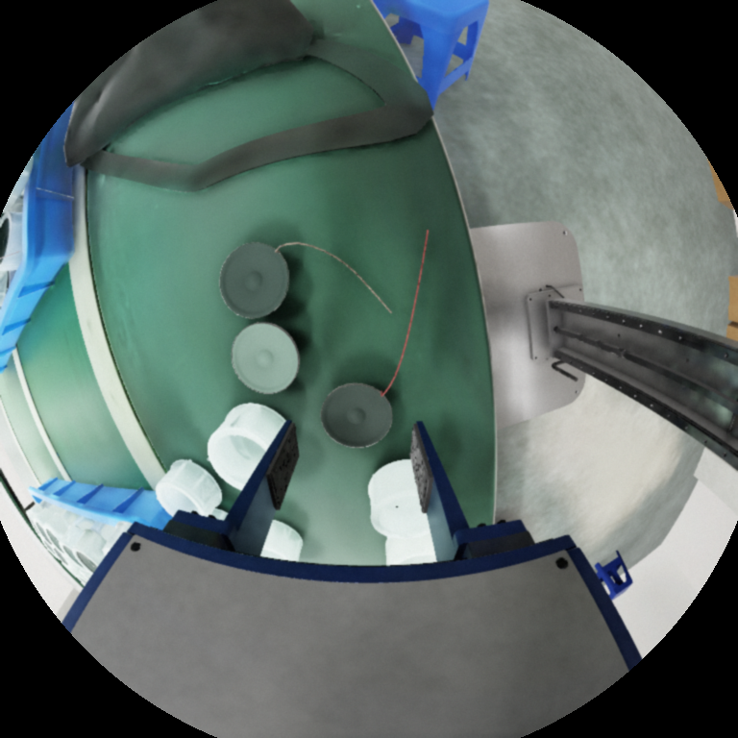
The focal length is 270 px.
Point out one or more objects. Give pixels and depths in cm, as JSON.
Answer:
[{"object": "dark grey disc", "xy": [344, 412], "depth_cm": 19.6}, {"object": "black shoulder bag", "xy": [405, 111], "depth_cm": 13.8}]

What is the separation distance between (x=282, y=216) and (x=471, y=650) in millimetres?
234

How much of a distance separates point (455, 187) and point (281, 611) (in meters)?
0.239

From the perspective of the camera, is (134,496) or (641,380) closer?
(134,496)

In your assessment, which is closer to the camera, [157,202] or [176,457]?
[157,202]

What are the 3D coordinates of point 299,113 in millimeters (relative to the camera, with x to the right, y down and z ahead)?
(-53, -195, 141)

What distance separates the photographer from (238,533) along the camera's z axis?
80 millimetres

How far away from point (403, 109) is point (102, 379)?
387 mm

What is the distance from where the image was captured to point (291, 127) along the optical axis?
14.5cm

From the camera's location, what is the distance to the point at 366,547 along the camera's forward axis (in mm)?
269

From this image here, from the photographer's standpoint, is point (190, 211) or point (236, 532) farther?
point (190, 211)

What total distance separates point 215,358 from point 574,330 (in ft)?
2.180

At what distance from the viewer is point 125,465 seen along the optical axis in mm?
245

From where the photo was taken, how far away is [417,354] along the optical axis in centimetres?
20.0

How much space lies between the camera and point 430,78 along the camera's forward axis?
1.655 feet

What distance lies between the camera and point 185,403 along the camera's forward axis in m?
0.214

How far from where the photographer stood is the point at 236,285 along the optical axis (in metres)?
0.167

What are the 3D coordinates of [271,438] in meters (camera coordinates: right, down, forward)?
(-0.070, 0.050, 0.184)
